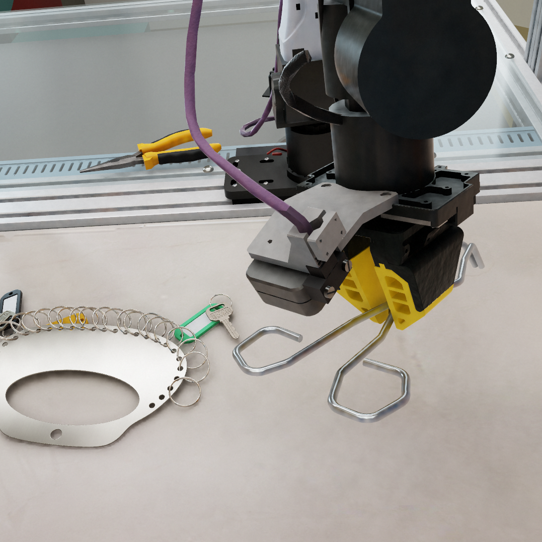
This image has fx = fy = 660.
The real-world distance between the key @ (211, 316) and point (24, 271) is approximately 209 mm.
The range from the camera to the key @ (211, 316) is 571 mm.
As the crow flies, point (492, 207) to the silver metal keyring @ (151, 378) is 376 mm.
